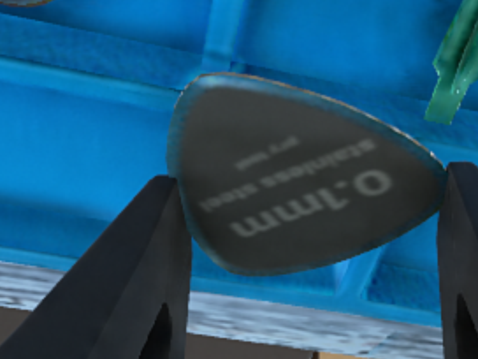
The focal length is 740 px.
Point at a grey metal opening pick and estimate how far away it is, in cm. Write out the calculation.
Pixel: (362, 189)
Edges: (165, 156), (430, 217)
Span in pixels = √((430 − 165)² + (217 − 156)²) = 272 px
Physical span ≈ 3.3 cm
Distance from the camera = focal length × physical span ÷ span in pixels = 740 × 3.3 ÷ 272 = 9.0 cm
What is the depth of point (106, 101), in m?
0.131
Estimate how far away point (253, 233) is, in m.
0.094
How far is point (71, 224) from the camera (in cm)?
14.9
